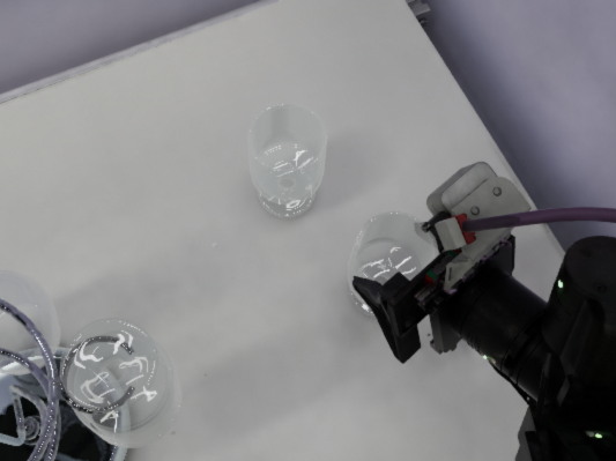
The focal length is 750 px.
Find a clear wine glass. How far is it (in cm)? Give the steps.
Pixel: (289, 187)
Edge pixels: (249, 160), (324, 160)
Size in the image = 324 - 249 = 75 px
Actual size ≈ 6.5 cm
Depth = focal length * actual size / size in the image = 750 * 6.5 / 75 = 65.0 cm
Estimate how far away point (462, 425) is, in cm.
66.8
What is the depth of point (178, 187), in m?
0.742
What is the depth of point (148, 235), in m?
0.722
